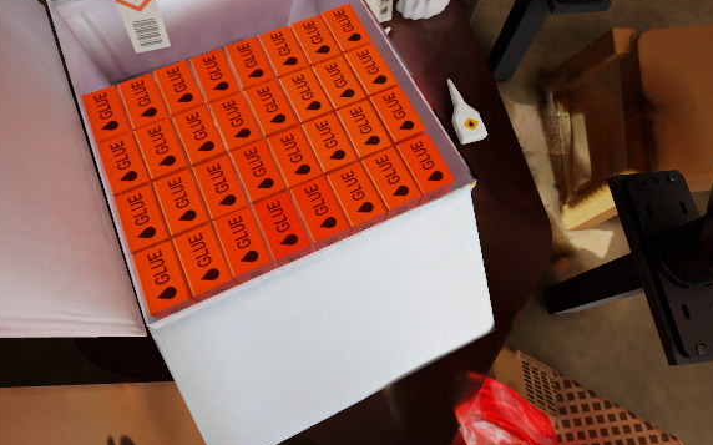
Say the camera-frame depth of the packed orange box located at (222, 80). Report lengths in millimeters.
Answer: 292
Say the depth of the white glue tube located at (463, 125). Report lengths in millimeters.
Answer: 521
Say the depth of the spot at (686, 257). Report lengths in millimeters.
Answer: 432
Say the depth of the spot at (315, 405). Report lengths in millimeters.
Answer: 254
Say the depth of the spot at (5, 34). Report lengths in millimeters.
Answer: 241
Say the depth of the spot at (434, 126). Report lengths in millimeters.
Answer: 294
